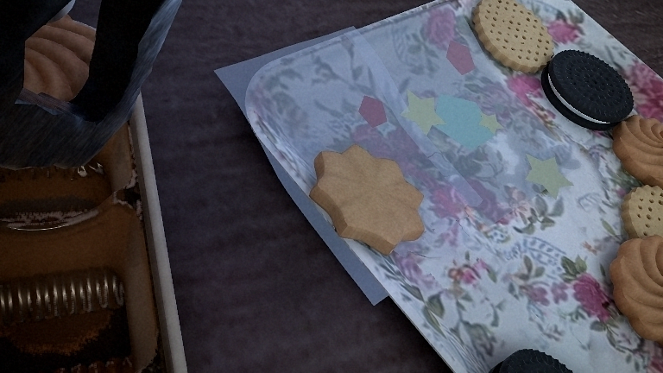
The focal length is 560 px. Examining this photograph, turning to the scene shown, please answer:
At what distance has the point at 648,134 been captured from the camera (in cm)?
26.3

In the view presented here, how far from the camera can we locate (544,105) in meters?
0.269

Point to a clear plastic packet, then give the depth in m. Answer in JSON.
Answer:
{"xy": [496, 179], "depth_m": 0.231}

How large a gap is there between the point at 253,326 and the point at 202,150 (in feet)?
0.221

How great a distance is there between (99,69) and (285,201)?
0.105 m

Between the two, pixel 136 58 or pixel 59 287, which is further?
pixel 59 287

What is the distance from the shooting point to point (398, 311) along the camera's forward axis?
188 millimetres

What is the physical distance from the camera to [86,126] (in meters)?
0.098

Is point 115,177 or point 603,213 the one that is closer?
point 115,177

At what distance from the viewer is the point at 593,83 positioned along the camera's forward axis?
0.897ft

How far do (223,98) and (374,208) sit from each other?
0.077m

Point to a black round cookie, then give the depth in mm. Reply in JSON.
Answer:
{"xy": [602, 91], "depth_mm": 270}

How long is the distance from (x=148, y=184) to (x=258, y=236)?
0.228 ft

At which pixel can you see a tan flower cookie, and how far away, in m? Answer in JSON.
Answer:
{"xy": [375, 201], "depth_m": 0.187}

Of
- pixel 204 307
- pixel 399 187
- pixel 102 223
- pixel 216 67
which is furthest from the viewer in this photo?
pixel 216 67

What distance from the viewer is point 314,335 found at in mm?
175

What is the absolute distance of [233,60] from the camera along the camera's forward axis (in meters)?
0.230

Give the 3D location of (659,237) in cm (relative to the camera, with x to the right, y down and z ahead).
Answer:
(13.0, 2.0, 22.1)

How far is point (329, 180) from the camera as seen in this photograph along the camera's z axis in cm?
18.4

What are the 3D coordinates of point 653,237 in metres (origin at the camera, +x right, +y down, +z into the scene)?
(0.127, 0.020, 0.221)
